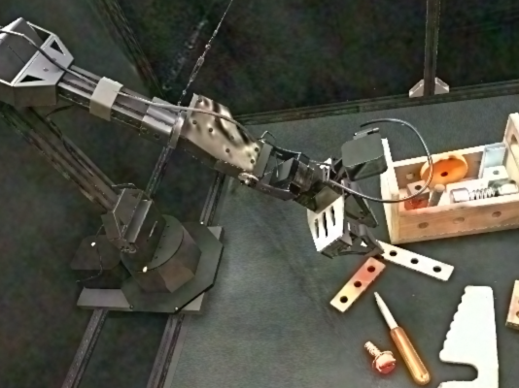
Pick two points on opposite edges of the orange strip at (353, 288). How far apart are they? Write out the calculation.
Actual size ≈ 11.1 cm
Edge pixels: (336, 308), (379, 261)
Size in pixels = sqrt((379 - 336)^2 + (308 - 261)^2) = 64 px
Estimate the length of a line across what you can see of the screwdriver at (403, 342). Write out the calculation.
Actual size ≈ 15.4 cm
Edge pixels: (376, 292), (425, 383)
Size in pixels = sqrt((425 - 376)^2 + (383 - 292)^2) = 103 px
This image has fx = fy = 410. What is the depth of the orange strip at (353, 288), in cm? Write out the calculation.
Distance from the camera = focal length * actual size / size in pixels = 410 * 11.1 / 64 = 71.1 cm
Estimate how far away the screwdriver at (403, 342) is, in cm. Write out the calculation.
Distance from the camera = focal length * actual size / size in pixels = 410 * 15.4 / 103 = 61.3 cm
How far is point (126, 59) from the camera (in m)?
0.91
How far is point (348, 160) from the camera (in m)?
0.49
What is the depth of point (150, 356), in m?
0.73
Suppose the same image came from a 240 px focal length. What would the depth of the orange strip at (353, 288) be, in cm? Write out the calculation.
Distance from the camera = focal length * actual size / size in pixels = 240 * 11.1 / 64 = 41.6 cm
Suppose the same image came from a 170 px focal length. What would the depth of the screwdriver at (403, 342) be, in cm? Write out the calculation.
Distance from the camera = focal length * actual size / size in pixels = 170 * 15.4 / 103 = 25.4 cm
